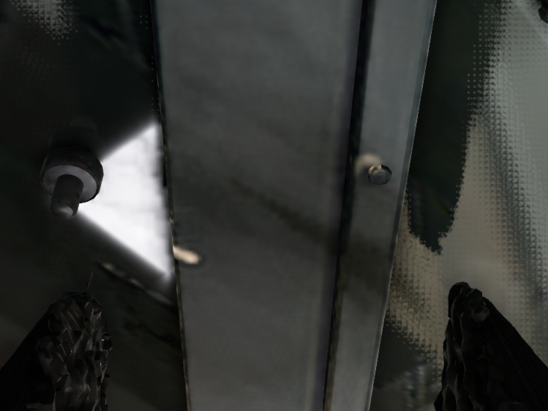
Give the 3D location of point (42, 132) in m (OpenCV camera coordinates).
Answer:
(-0.028, -0.009, 0.106)

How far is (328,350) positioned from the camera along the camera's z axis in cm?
13.0

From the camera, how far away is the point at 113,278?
0.124 m

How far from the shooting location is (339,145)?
103 mm

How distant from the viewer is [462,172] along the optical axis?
11.0 cm

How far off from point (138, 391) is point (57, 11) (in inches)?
2.81

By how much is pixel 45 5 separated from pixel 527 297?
0.251 feet

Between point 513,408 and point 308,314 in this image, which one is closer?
point 513,408

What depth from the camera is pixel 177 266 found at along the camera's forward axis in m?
0.119

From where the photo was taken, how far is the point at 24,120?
0.105 m

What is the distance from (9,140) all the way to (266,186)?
0.103 ft

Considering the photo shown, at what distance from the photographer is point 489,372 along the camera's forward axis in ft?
0.309

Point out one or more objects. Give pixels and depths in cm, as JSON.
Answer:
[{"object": "small black screw", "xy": [82, 177], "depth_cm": 10.6}]

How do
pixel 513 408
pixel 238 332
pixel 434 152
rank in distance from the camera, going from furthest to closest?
pixel 238 332 > pixel 434 152 > pixel 513 408

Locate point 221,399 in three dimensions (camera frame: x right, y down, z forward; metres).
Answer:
(-0.008, 0.031, 0.141)

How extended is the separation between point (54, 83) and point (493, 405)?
59 mm

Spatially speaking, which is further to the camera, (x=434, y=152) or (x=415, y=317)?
(x=415, y=317)

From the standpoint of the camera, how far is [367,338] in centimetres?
12.5
